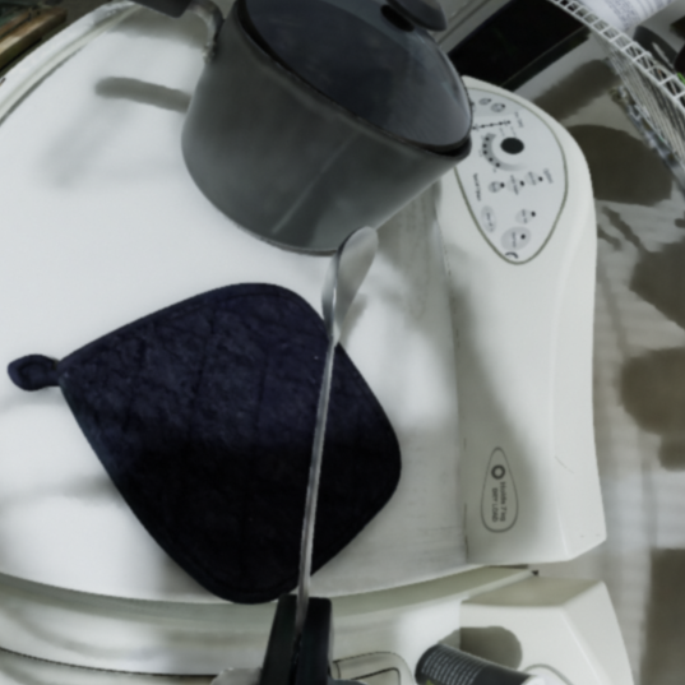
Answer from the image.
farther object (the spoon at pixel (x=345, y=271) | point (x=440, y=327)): Point (x=440, y=327)
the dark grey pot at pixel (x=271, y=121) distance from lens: 15.6 cm
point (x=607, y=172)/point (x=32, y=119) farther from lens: Point (x=607, y=172)
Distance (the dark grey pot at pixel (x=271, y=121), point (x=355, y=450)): 18.9 cm
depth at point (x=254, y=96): 14.9 cm
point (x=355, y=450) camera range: 21.5 cm
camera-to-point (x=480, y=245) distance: 34.2 cm
